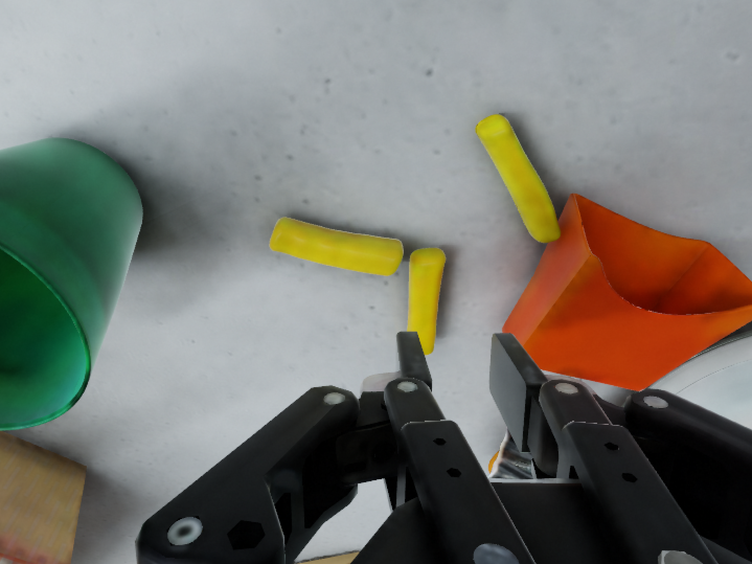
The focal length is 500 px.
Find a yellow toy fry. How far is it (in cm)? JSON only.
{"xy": [524, 193], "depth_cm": 18.6}
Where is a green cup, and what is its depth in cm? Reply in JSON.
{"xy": [1, 270], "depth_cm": 19.0}
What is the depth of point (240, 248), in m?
0.211
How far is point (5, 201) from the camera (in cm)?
13.0
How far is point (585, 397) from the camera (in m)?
0.118
